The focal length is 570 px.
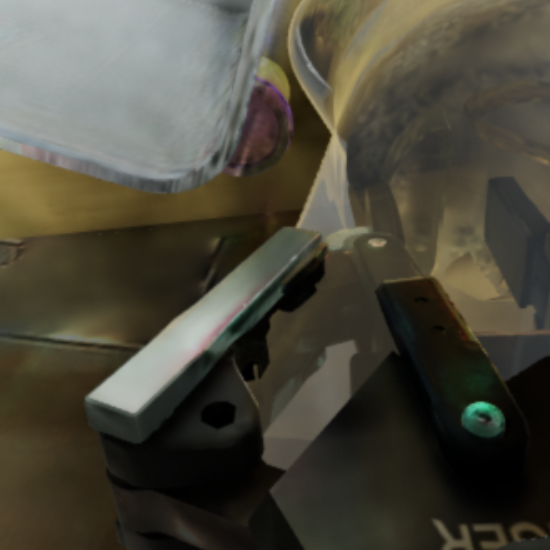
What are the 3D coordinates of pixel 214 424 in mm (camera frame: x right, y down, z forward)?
(-9, 22, 90)

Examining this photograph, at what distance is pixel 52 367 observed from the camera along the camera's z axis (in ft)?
0.89

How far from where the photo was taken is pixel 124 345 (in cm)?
27.3

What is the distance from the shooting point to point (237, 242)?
12.81 inches

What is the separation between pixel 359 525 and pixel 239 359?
38 millimetres

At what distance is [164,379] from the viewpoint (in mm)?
86

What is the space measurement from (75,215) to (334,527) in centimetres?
32.9

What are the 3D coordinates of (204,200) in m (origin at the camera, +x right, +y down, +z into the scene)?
(-0.042, -0.047, 0.346)

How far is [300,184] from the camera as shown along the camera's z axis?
33.1cm

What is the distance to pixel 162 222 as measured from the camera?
0.36 metres

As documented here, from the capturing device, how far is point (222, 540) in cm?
8.4

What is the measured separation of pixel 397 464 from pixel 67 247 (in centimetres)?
31.8

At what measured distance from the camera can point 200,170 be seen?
154 mm

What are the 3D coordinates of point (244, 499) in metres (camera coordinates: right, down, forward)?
(-0.004, 0.031, 0.084)

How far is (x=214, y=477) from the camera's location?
0.09 metres

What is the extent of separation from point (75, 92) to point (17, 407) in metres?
0.14

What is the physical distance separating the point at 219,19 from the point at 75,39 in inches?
3.10
